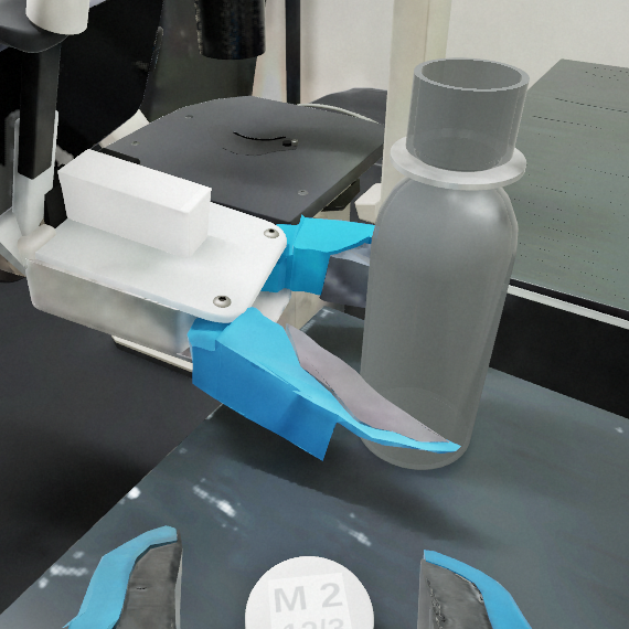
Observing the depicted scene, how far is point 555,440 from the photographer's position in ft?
0.948

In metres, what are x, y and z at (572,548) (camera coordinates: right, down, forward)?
(0.099, 0.090, 0.245)

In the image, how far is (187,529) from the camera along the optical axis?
247 millimetres

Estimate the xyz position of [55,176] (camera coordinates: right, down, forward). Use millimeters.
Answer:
(-112, -60, 273)

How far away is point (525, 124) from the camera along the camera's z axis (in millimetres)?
600

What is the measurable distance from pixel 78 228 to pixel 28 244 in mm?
24

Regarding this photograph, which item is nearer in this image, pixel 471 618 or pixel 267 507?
pixel 471 618

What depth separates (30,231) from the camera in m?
0.265

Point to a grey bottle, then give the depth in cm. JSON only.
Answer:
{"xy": [423, 262], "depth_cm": 21.2}

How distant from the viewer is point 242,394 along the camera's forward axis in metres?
0.248

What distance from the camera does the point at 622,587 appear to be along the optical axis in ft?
0.763

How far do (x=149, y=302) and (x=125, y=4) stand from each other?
12.8 cm

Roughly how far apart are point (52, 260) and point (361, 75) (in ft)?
3.449

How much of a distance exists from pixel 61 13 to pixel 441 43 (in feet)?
0.835

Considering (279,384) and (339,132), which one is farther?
(339,132)

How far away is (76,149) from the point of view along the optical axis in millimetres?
290

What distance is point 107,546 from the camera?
0.240 meters

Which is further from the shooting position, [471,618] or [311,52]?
[311,52]
